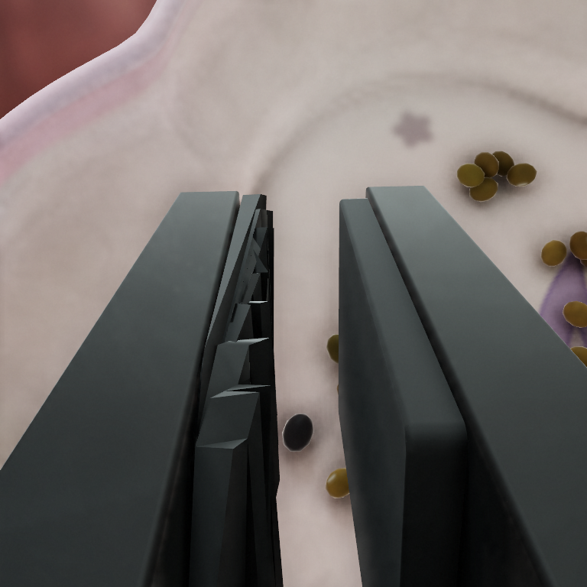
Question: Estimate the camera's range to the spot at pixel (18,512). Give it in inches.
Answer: 1.1 in.

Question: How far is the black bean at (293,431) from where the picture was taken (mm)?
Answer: 103 mm.

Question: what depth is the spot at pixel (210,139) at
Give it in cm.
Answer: 10.7 cm.

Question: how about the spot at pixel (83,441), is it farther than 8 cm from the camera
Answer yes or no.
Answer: No.

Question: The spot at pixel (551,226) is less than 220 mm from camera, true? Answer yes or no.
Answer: Yes.

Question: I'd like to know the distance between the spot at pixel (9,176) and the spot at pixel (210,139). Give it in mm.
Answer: 31 mm.

